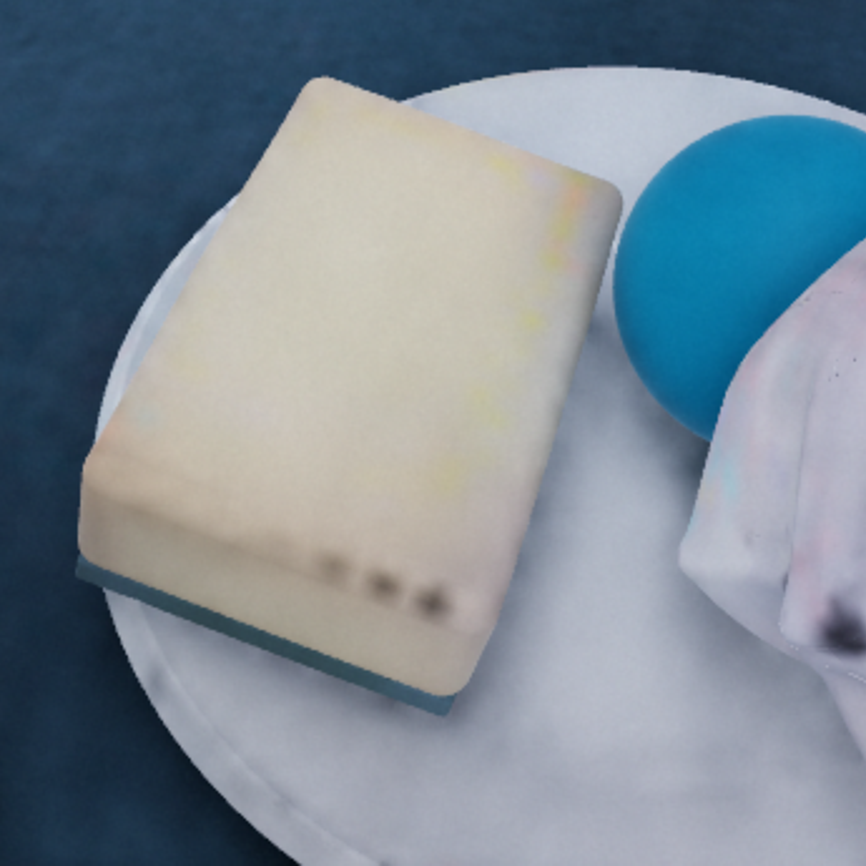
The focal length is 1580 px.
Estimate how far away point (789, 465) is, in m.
0.220
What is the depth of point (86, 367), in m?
0.320
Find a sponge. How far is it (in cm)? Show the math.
Location: (427, 269)
Edges: (168, 314), (549, 458)
Apparent span = sqrt((549 - 168)^2 + (458 - 314)^2) = 407 px
Physical span: about 6.8 cm
Depth = focal length * physical span / apparent span = 1580 * 6.8 / 407 = 26.4 cm
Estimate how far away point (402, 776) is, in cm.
24.9
